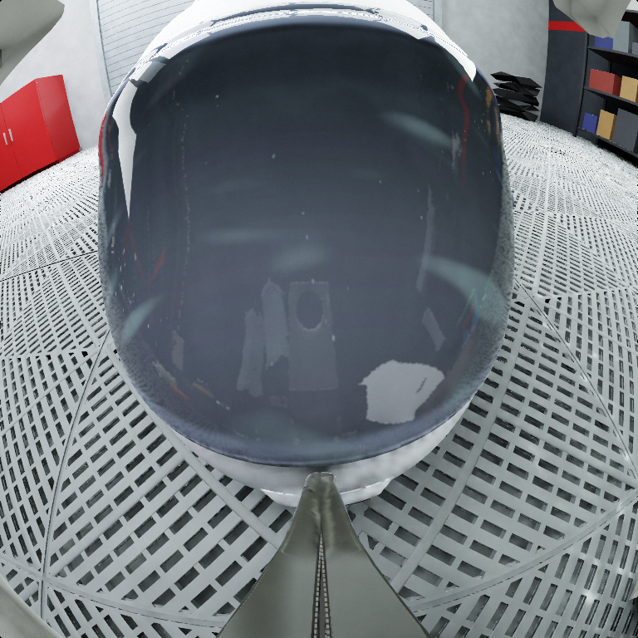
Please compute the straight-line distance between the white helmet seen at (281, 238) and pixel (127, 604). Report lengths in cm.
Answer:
19.8 cm
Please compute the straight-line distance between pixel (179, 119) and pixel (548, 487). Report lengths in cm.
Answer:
25.5 cm
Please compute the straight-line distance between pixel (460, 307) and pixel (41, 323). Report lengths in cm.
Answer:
41.6 cm
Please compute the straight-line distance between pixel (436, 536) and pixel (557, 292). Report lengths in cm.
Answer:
26.6 cm
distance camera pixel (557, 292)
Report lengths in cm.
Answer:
25.4 cm
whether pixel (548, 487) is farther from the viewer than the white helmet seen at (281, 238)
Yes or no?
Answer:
yes
